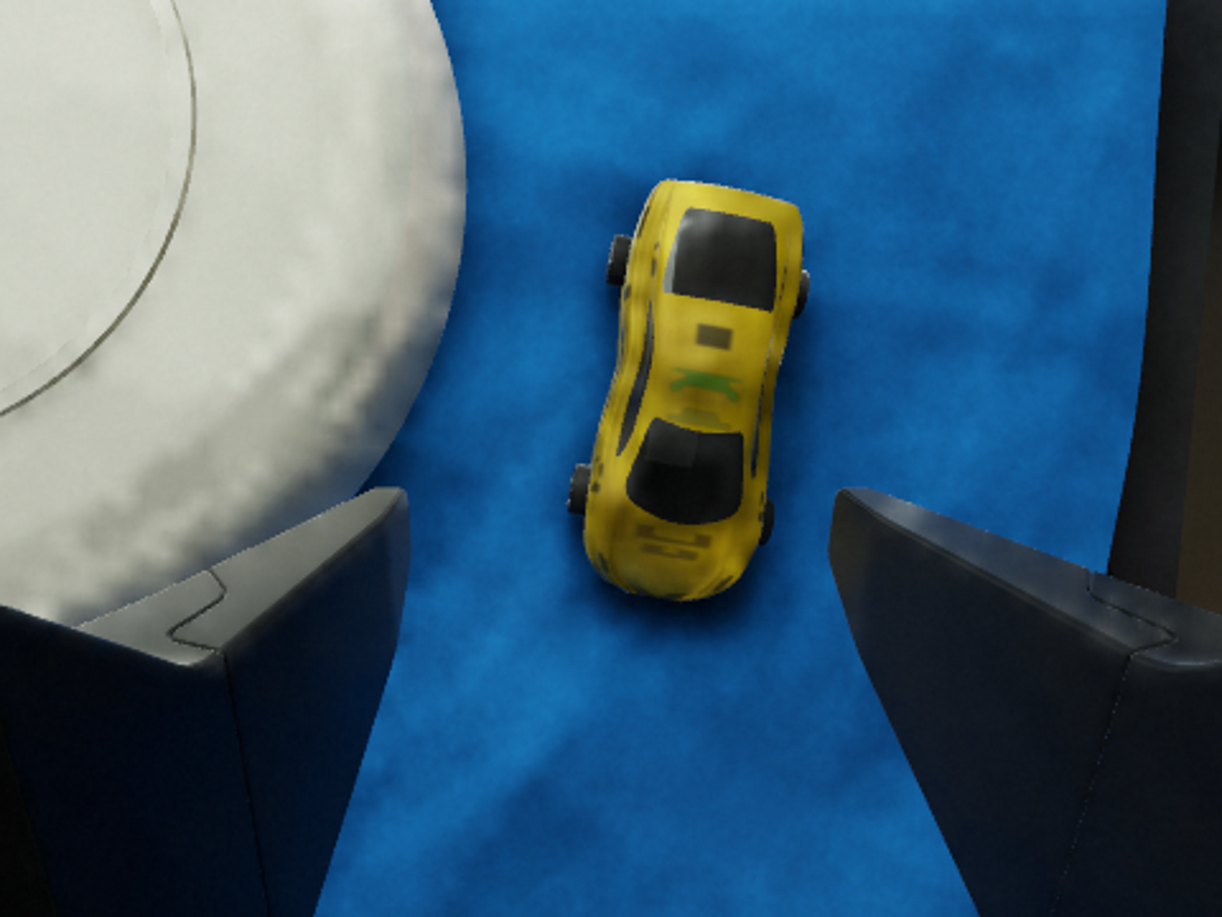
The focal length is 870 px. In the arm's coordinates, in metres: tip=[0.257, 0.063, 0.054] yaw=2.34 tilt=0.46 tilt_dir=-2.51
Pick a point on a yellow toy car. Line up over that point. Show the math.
Yellow toy car: at (686, 536)
Going straight down, the gripper lands at: (578, 523)
Gap right in the image ≈ 0.018 m
Gap up in the image ≈ -0.003 m
Image right, in the arm's axes = (cos(yaw), sin(yaw)) = (cos(2.34), sin(2.34)) = (-0.696, 0.718)
Image up, in the arm's axes = (-sin(yaw), cos(yaw)) = (-0.718, -0.696)
Move = gap right × image right + gap up × image up = 0.018 × (-0.696, 0.718) + (-0.003) × (-0.718, -0.696) = (-0.010, 0.015) m
New position = tip + move = (0.257, 0.063) + (-0.010, 0.015) = (0.247, 0.078) m
Length of the move = √((-0.010)² + 0.015²) = 0.018 m
Already lined up (within 0.02 m)? 0.018 < 0.02, so yes
